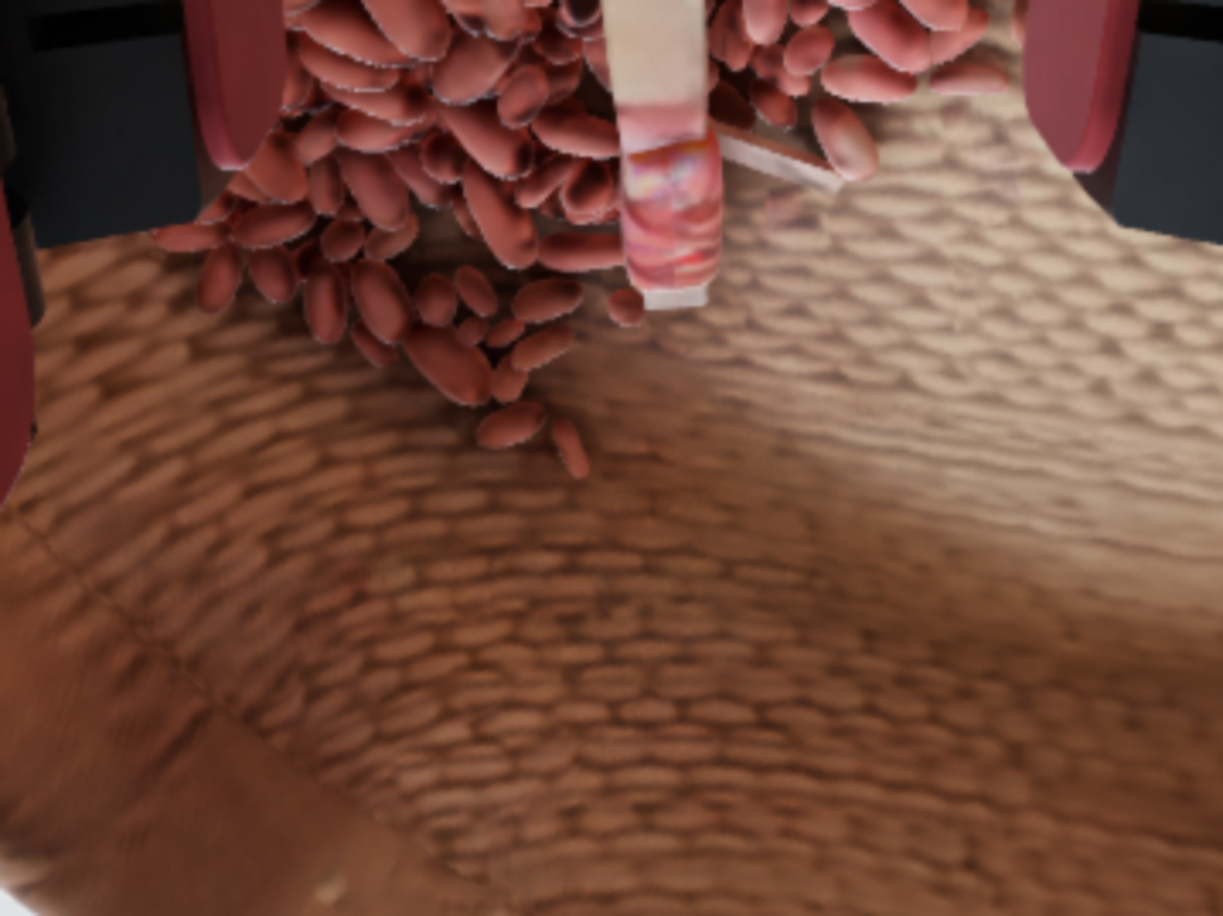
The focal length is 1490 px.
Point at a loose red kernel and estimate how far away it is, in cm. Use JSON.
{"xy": [846, 137], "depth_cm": 25.3}
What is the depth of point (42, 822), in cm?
27.5
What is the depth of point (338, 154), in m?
0.282
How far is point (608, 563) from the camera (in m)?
0.343
